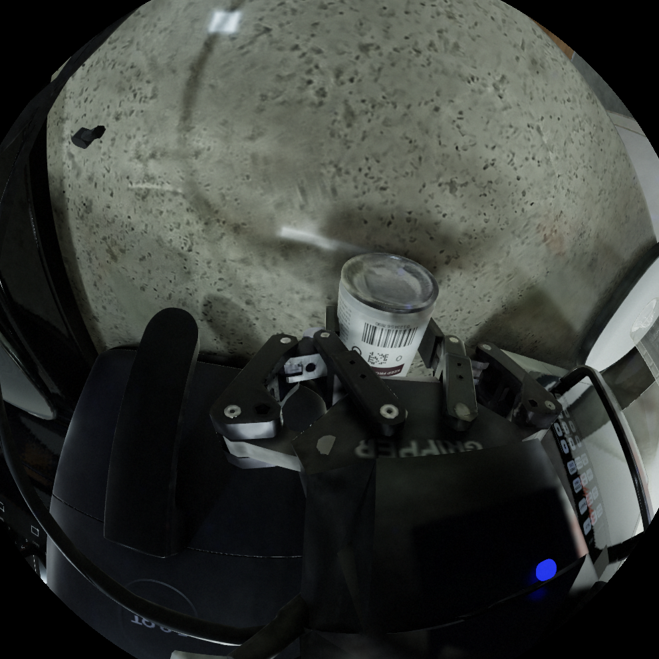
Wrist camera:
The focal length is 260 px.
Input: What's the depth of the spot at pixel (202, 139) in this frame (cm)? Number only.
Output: 9.5
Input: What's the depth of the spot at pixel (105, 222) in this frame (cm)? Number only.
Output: 11.4
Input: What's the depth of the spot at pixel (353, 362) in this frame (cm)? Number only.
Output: 9.7
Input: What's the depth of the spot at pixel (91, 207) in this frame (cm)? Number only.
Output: 10.4
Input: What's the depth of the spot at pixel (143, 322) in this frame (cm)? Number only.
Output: 17.8
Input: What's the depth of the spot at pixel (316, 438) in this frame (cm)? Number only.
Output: 7.5
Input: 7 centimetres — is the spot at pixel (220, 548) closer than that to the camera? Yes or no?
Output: No
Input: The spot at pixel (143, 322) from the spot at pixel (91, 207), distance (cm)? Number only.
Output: 10.5
